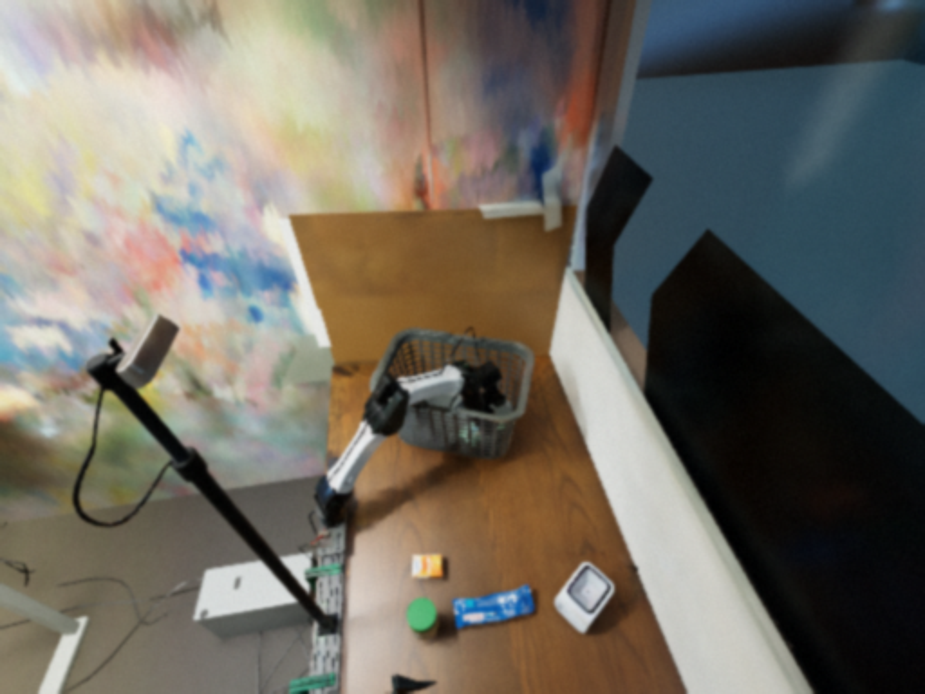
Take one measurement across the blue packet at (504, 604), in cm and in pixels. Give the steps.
Real span ≈ 18.7 cm
Edge pixels: (455, 614), (532, 599)
Span in pixels = √((532 − 455)² + (614 − 599)²) = 78 px
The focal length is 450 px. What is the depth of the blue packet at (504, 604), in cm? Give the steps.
Distance = focal length × real span ÷ span in pixels = 450 × 18.7 ÷ 78 = 107.9 cm
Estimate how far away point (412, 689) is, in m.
0.840
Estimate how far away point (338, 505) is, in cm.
114.7
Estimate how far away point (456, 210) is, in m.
1.295
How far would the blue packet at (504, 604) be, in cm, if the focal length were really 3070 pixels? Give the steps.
Distance = focal length × real span ÷ span in pixels = 3070 × 18.7 ÷ 78 = 736.0 cm
